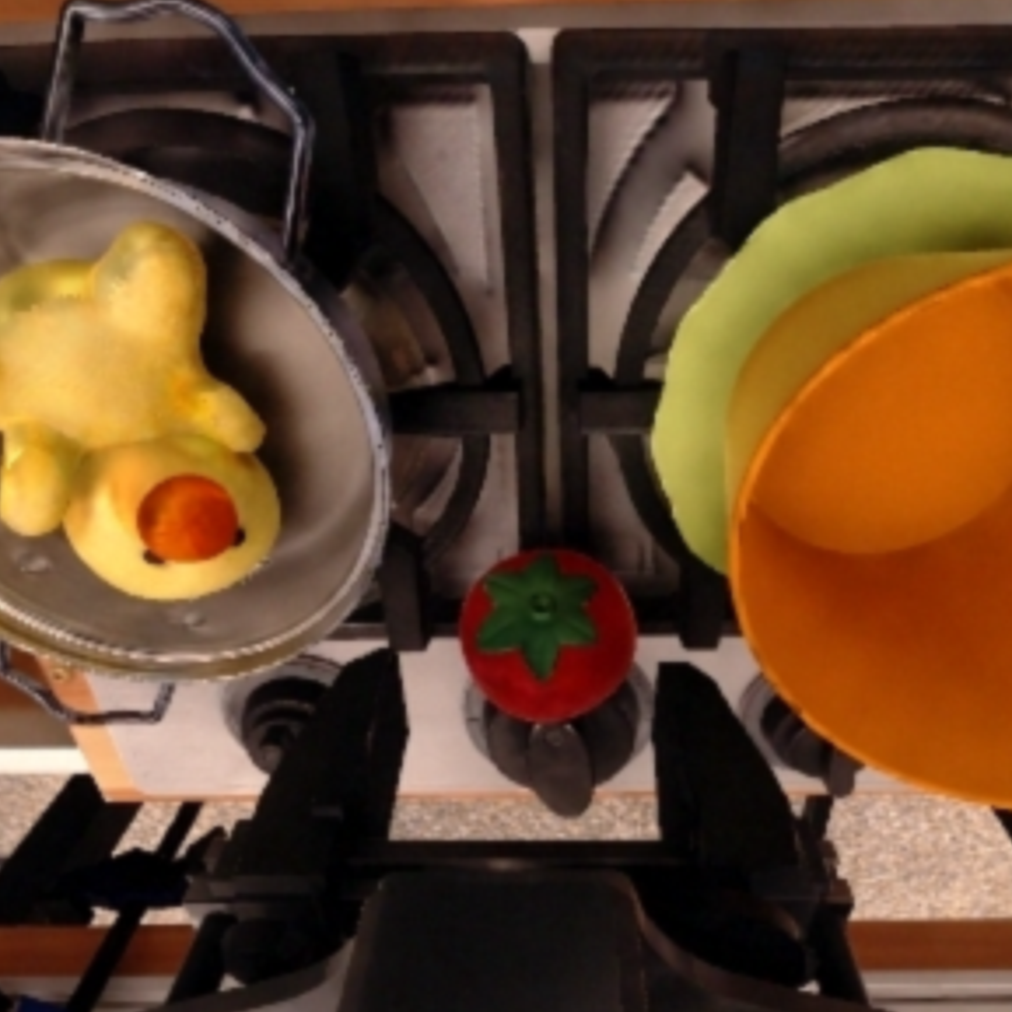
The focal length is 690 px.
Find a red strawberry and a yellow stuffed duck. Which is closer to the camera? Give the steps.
Red strawberry: pixel (558, 621), depth ≈ 14.6 cm
Yellow stuffed duck: pixel (82, 407), depth ≈ 11.5 cm
Comparison: 11.5 < 14.6
Closer: yellow stuffed duck
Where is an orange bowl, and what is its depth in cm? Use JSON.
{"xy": [905, 425], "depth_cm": 13.5}
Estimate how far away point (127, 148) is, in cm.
12.8
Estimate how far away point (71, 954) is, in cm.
31.6
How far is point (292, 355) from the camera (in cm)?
14.0
